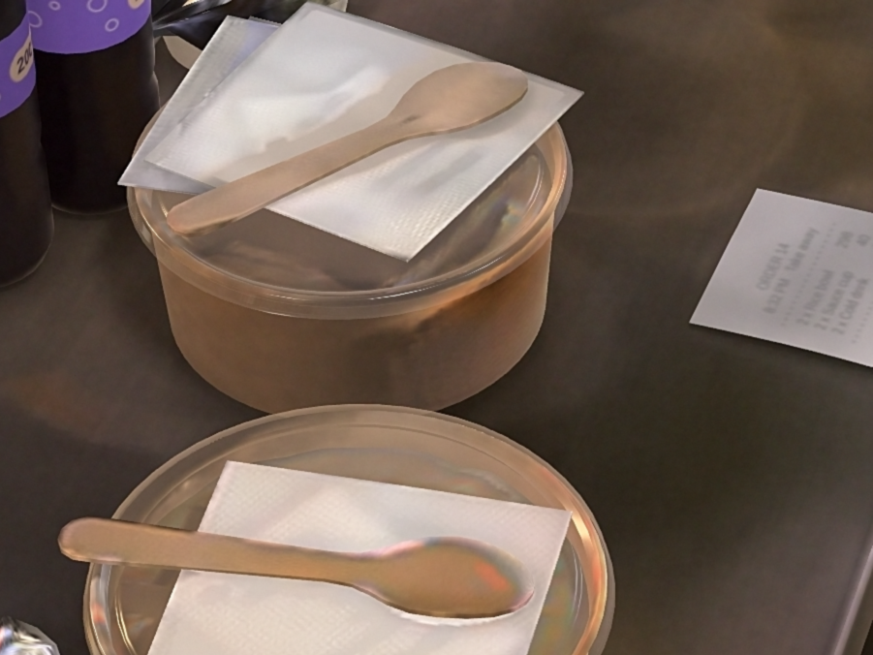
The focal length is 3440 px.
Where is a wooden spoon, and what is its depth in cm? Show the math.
Location: (464, 572)
Edge pixels: (67, 556), (533, 581)
Size in pixels = sqrt((533 - 67)^2 + (581 - 556)^2) = 467 px
Physical size: about 13.1 cm
Depth = focal length * physical size / size in pixels = 3440 * 13.1 / 467 = 96.5 cm
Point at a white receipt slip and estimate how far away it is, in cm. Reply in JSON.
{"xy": [786, 268], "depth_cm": 114.6}
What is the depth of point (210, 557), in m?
0.96
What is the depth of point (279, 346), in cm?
108.0
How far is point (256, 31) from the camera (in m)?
1.16
